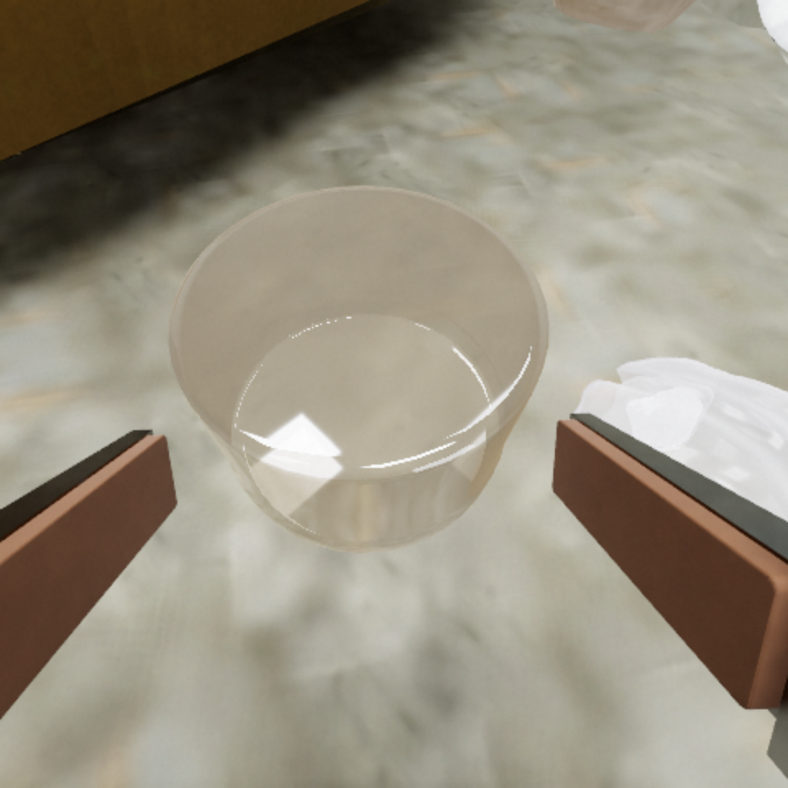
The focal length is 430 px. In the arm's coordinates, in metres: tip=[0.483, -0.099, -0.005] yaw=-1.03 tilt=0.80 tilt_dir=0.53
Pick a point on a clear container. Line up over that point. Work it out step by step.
Clear container: at (375, 381)
Going straight down, the gripper lands at: (369, 534)
Offset right in the image: about 0.003 m
Offset up in the image: about 0.017 m
Image right, in the arm's axes = (cos(yaw), sin(yaw)) = (cos(-1.03), sin(-1.03)) = (0.515, -0.857)
Image up, in the arm's axes = (-sin(yaw), cos(yaw)) = (0.857, 0.515)
Move = offset right * image right + offset up * image up = 0.003 * (0.515, -0.857) + 0.017 * (0.857, 0.515) = (0.016, 0.006) m
Goal = tip + move = (0.483, -0.099) + (0.016, 0.006) = (0.499, -0.093) m
Length of the move = sqrt(0.016^2 + 0.006^2) = 0.017 m
Lined up to begin with (within 0.02 m)? 0.017 < 0.02, so yes
